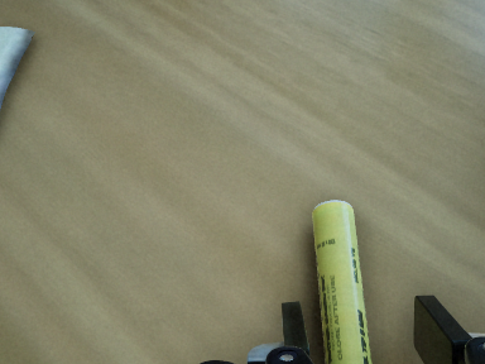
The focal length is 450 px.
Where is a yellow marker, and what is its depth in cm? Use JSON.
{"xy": [349, 362], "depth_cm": 16.0}
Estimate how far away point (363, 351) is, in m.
0.163
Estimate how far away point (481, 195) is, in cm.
21.6
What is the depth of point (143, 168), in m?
0.229
